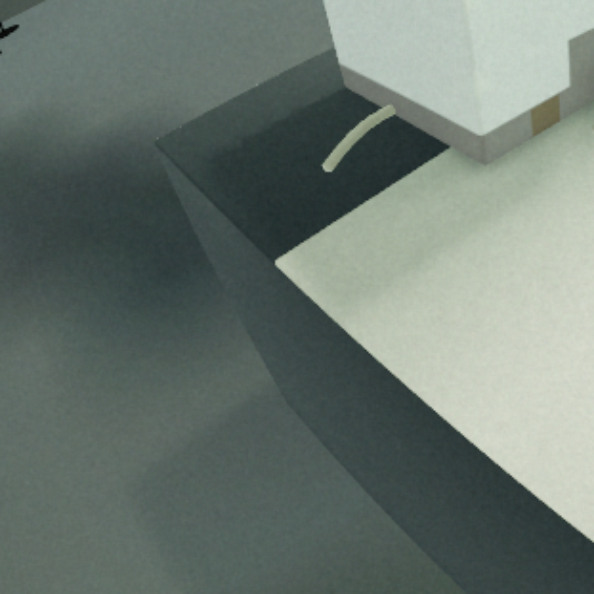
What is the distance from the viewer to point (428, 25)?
0.561 m

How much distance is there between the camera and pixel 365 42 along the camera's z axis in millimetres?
706

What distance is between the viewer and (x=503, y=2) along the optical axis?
0.508 metres

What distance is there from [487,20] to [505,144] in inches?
5.95

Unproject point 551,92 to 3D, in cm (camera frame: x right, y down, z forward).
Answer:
(28.5, -22.7, 60.5)

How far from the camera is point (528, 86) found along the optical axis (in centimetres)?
58.4

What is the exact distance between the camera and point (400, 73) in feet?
2.206

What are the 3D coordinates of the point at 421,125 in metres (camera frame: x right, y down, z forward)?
(0.150, -0.208, 0.698)

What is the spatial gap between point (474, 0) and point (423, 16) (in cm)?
7.7

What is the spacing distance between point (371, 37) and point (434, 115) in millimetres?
133

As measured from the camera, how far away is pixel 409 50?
62.3 cm

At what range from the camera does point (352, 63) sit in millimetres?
775

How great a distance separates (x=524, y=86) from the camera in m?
0.582

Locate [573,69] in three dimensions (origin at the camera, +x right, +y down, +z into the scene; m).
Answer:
(0.316, -0.257, 0.602)

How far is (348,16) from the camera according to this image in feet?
2.316
